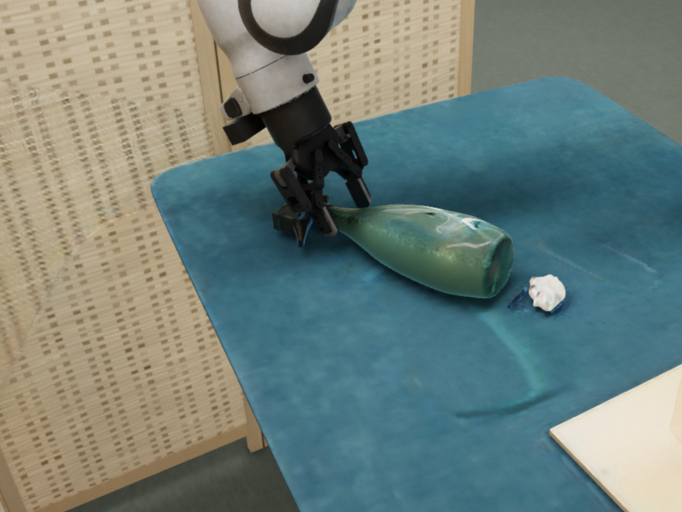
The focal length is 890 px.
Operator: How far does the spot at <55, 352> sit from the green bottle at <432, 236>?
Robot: approximately 78 centimeters
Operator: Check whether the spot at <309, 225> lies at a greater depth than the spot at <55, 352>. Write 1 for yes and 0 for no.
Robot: 0
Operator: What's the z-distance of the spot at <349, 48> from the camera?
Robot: approximately 147 centimeters
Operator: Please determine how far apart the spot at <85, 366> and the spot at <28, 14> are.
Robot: approximately 61 centimeters
